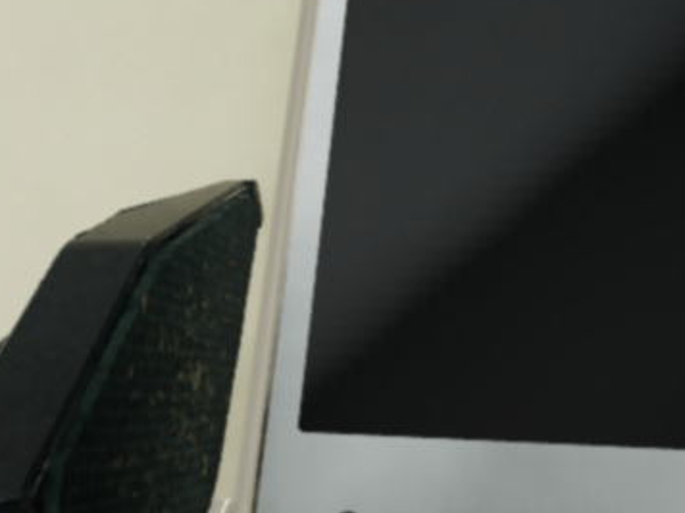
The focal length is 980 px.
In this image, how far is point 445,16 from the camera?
0.108 m

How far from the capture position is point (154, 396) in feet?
0.260

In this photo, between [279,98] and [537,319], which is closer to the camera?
[537,319]

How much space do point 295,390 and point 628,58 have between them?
0.050 metres

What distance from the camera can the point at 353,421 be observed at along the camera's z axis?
0.308 ft

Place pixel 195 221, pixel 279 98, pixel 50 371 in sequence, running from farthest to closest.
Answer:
pixel 279 98, pixel 195 221, pixel 50 371

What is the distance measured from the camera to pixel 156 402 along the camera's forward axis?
8.0 cm

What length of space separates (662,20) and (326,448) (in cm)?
5.8

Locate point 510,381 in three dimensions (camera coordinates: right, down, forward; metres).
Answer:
(0.016, 0.012, 0.093)

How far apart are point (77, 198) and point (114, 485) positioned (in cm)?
13.2

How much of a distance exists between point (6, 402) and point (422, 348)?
0.133 ft

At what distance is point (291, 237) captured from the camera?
10.2cm

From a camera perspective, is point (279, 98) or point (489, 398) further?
point (279, 98)

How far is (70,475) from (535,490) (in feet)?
0.140

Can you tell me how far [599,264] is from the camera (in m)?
0.095

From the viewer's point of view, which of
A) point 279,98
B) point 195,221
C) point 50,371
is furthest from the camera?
point 279,98

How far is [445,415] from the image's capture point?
93 mm

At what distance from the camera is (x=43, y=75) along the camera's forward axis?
0.206 meters

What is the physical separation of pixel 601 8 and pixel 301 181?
38 mm

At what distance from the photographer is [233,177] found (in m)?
0.193

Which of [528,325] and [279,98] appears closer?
[528,325]

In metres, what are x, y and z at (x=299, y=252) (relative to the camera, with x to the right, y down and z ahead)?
(-0.004, 0.000, 0.101)

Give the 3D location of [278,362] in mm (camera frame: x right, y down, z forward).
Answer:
(-6, 10, 97)
